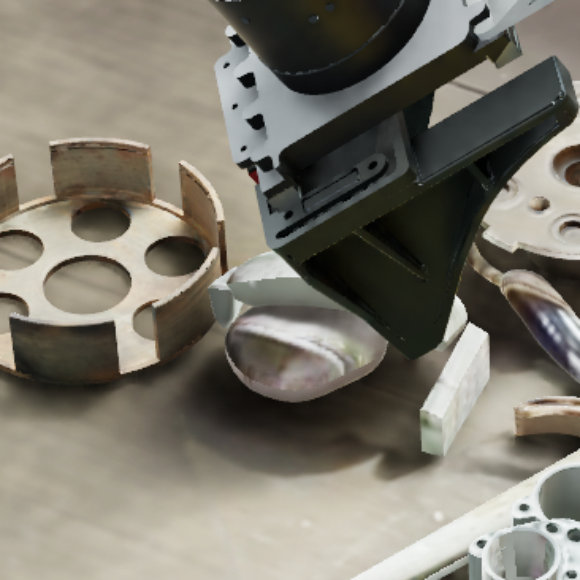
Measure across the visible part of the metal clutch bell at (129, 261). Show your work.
Actual size ≈ 7.9 cm
Edges: (38, 261), (226, 261)
Size in pixels = 226 - 38 = 188 px
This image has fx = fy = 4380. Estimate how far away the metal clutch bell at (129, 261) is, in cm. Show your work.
Depth = focal length * actual size / size in pixels = 4380 * 7.9 / 188 = 184.1 cm
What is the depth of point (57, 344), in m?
1.729
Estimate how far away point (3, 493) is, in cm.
170.1
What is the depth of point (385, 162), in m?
1.290
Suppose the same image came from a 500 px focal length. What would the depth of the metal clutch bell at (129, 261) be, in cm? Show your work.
Depth = focal length * actual size / size in pixels = 500 * 7.9 / 188 = 21.0 cm
